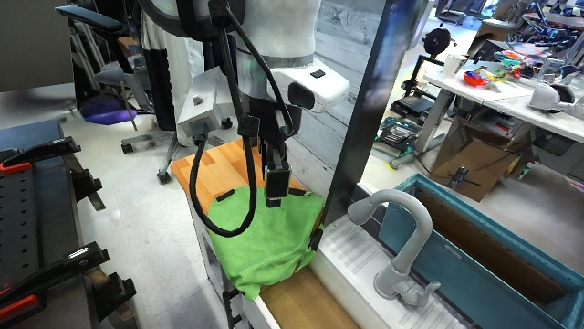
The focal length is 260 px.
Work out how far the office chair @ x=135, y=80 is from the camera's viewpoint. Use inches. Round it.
44 inches
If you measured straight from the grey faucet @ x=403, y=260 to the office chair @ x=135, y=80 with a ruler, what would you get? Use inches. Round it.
48 inches
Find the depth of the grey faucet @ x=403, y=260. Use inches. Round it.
16 inches
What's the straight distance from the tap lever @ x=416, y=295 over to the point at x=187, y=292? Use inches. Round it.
34 inches
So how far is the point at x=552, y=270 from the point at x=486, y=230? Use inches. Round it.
3 inches
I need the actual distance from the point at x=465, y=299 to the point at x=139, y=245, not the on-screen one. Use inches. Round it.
47 inches
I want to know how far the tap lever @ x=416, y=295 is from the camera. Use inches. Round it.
16 inches
